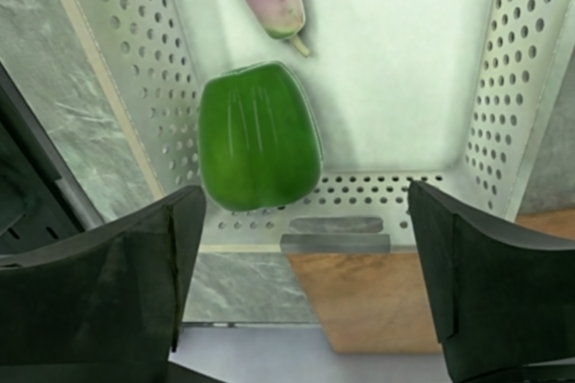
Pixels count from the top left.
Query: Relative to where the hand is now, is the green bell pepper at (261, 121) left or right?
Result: left
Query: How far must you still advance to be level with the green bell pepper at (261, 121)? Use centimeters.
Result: ~5.5 centimeters
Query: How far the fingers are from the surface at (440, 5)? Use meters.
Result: ~0.143 meters
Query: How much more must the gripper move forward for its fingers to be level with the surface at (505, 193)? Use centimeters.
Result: ~1.9 centimeters
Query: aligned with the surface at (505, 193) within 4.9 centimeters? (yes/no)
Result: no
